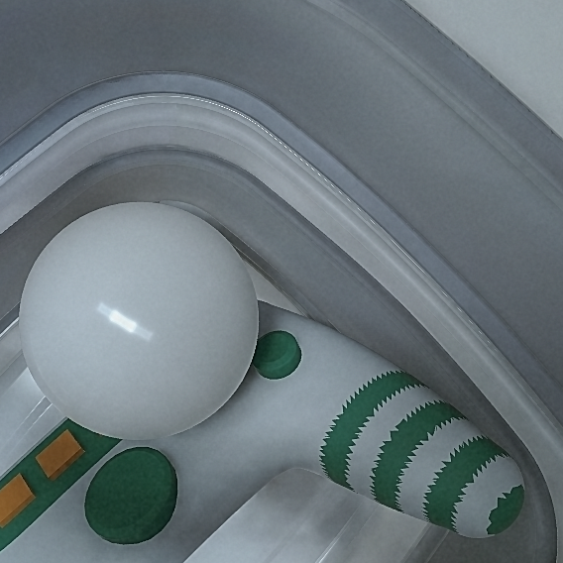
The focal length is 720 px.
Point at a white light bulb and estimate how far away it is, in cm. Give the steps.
Location: (151, 283)
Endpoints: (19, 321), (258, 321)
Apparent size = 258 − 19 = 239 px
Actual size ≈ 5.6 cm
Depth = focal length × actual size ÷ apparent size = 720 × 5.6 ÷ 239 = 16.9 cm
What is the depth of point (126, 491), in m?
0.189
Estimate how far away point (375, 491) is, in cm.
18.9
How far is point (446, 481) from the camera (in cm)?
17.8
